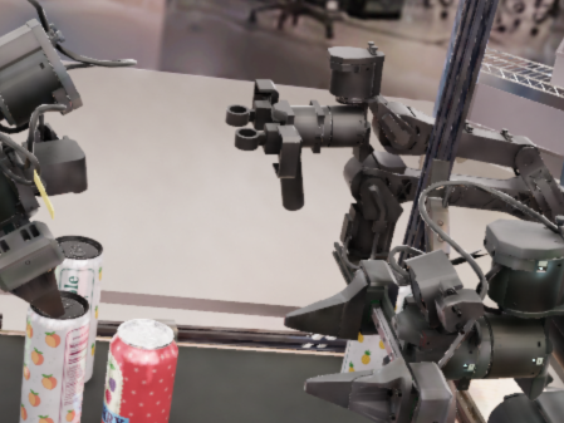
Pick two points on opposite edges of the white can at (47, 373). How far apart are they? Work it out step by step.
Physical size: about 5.7 cm
Edge pixels: (22, 371), (84, 376)
Size in pixels = sqrt((84 - 22)^2 + (376 - 371)^2) = 62 px
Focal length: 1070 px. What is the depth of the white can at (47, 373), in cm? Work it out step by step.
Depth = focal length * physical size / size in pixels = 1070 * 5.7 / 62 = 98.4 cm
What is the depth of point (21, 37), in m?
0.840
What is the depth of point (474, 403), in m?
1.198
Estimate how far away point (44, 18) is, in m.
0.849
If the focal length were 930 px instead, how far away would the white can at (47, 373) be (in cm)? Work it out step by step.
Depth = focal length * physical size / size in pixels = 930 * 5.7 / 62 = 85.5 cm
